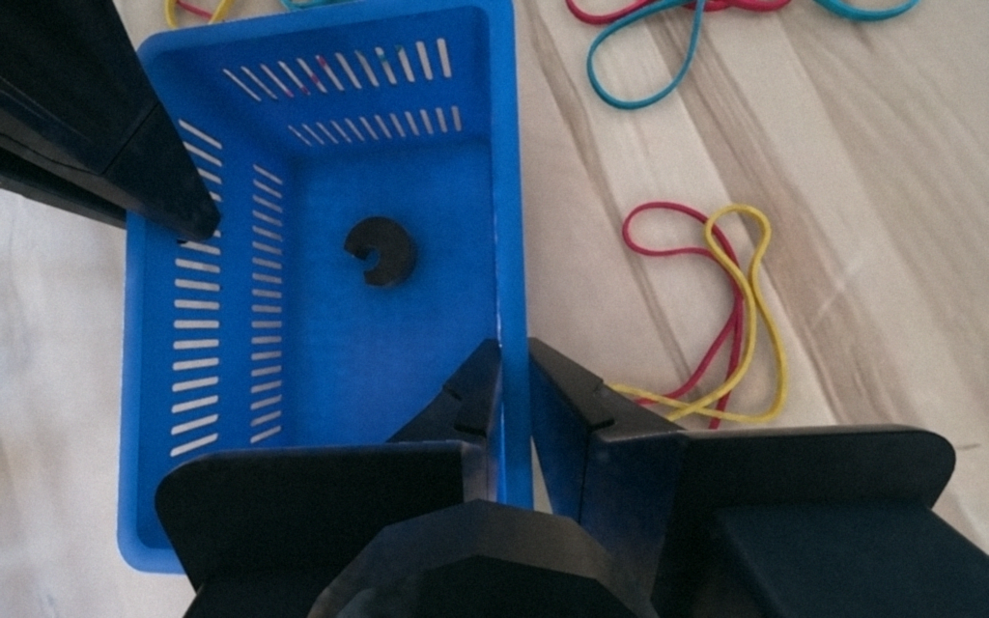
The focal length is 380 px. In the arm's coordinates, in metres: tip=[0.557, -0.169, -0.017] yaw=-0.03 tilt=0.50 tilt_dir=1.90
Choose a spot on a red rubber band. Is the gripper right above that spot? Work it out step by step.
Red rubber band: pixel (735, 350)
Where the gripper would land: (522, 349)
Offset right in the picture ~ 0.083 m
Offset up in the picture ~ -0.002 m
Picture right, in the arm's axes = (cos(yaw), sin(yaw)) = (cos(-0.03), sin(-0.03)) = (1.000, -0.030)
Picture up, in the arm's axes = (-sin(yaw), cos(yaw)) = (0.030, 1.000)
Move = offset right * picture right + offset up * picture up = 0.083 * (1.000, -0.030) + (-0.002) * (0.030, 1.000) = (0.083, -0.004) m
New position = tip + move = (0.557, -0.169) + (0.083, -0.004) = (0.640, -0.173) m
Length of the move = sqrt(0.083**2 + (-0.004)**2) = 0.083 m
Lined up (within 0.02 m)? 0.083 >= 0.02, so no
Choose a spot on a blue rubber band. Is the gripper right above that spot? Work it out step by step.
Blue rubber band: pixel (651, 8)
Where the gripper would land: (522, 349)
Offset right in the picture ~ 0.058 m
Offset up in the picture ~ 0.141 m
Picture right, in the arm's axes = (cos(yaw), sin(yaw)) = (cos(-0.03), sin(-0.03)) = (1.000, -0.030)
Picture up, in the arm's axes = (-sin(yaw), cos(yaw)) = (0.030, 1.000)
Move = offset right * picture right + offset up * picture up = 0.058 * (1.000, -0.030) + 0.141 * (0.030, 1.000) = (0.062, 0.139) m
New position = tip + move = (0.557, -0.169) + (0.062, 0.139) = (0.619, -0.030) m
Length of the move = sqrt(0.062**2 + 0.139**2) = 0.152 m
Lined up (within 0.02 m)? 0.152 >= 0.02, so no
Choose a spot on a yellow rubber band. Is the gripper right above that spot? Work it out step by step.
Yellow rubber band: pixel (748, 294)
Where the gripper would land: (522, 349)
Offset right in the picture ~ 0.086 m
Offset up in the picture ~ 0.020 m
Picture right, in the arm's axes = (cos(yaw), sin(yaw)) = (cos(-0.03), sin(-0.03)) = (1.000, -0.030)
Picture up, in the arm's axes = (-sin(yaw), cos(yaw)) = (0.030, 1.000)
Move = offset right * picture right + offset up * picture up = 0.086 * (1.000, -0.030) + 0.020 * (0.030, 1.000) = (0.087, 0.017) m
New position = tip + move = (0.557, -0.169) + (0.087, 0.017) = (0.644, -0.152) m
Length of the move = sqrt(0.087**2 + 0.017**2) = 0.089 m
Lined up (within 0.02 m)? 0.089 >= 0.02, so no
